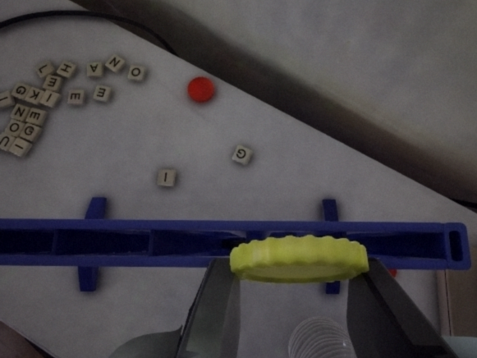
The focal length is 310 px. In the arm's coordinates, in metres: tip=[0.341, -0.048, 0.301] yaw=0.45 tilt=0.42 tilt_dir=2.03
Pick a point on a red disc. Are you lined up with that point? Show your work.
Red disc: at (199, 93)
Where the gripper would land: (271, 254)
Offset right in the image ≈ -0.087 m
Offset up in the image ≈ 0.193 m
Image right, in the arm's axes = (cos(yaw), sin(yaw)) = (cos(0.45), sin(0.45)) = (0.900, 0.435)
Image up, in the arm's axes = (-sin(yaw), cos(yaw)) = (-0.435, 0.900)
Move = offset right * image right + offset up * image up = -0.087 * (0.900, 0.435) + 0.193 * (-0.435, 0.900) = (-0.162, 0.136) m
Goal = tip + move = (0.341, -0.048) + (-0.162, 0.136) = (0.179, 0.088) m
Distance to move = sqrt((-0.162)^2 + 0.136^2) = 0.212 m
Lined up (within 0.02 m)? 0.212 >= 0.02, so no
